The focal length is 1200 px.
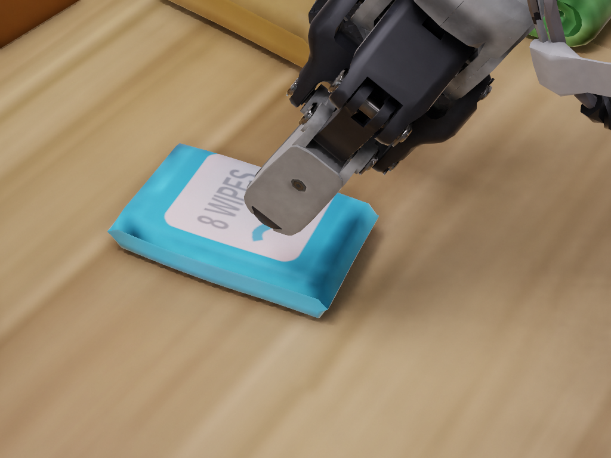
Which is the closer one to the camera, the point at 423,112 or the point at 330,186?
the point at 423,112

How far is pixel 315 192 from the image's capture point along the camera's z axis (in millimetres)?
347

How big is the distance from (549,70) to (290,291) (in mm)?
165

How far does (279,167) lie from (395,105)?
0.049 m

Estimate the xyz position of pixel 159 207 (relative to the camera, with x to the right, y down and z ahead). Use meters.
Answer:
(-0.052, -0.008, 0.429)

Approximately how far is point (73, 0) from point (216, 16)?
0.070 meters

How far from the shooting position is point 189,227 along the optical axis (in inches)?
16.62

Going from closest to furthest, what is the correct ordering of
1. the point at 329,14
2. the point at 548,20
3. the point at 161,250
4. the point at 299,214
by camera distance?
the point at 548,20, the point at 329,14, the point at 299,214, the point at 161,250

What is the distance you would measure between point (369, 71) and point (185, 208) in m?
0.140

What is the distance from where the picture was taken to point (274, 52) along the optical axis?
0.520m

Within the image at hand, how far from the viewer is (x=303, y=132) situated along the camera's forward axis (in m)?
0.332

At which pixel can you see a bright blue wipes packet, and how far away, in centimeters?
(259, 262), 41.1 centimeters

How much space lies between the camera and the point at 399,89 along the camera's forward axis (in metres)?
0.307

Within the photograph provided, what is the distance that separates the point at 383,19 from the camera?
0.308 meters

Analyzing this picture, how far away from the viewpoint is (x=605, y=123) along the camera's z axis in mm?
281

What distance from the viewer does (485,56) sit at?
309mm

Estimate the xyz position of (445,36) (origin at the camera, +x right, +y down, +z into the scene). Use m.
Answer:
(0.036, -0.049, 0.309)

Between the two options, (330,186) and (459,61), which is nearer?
(459,61)
